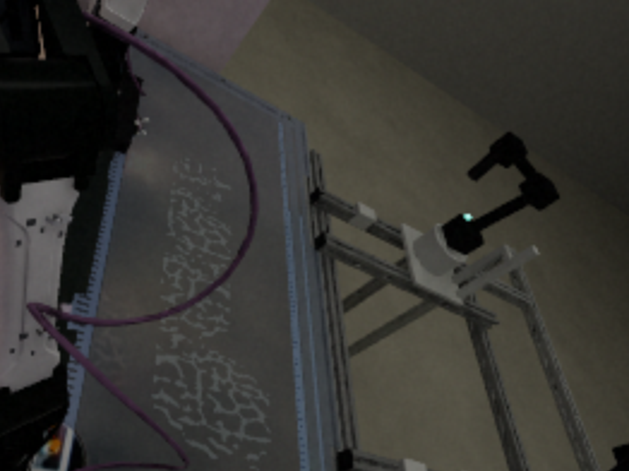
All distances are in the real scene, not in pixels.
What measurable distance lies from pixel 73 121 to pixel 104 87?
0.108ft

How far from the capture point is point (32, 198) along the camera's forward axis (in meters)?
0.331

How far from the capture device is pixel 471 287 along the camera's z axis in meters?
1.248

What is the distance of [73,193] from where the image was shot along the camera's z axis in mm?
357

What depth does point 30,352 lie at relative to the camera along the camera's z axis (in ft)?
1.304

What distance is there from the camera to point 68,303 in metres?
0.666

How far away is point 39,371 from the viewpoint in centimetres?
41.8

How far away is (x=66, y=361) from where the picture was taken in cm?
61.9

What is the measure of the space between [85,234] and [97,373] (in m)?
0.473

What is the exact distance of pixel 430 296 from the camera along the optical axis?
1263mm

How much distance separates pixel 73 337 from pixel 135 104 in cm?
46.6

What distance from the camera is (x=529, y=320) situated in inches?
59.93

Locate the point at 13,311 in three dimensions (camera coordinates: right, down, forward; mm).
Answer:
(-223, 56, 366)

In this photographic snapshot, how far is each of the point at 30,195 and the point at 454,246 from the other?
1.004m

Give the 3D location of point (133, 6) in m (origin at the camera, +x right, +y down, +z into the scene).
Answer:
(-0.266, -0.322, 0.778)

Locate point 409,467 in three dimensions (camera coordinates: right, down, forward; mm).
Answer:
(138, 365, 854)

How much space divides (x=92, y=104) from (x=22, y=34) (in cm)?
7.5
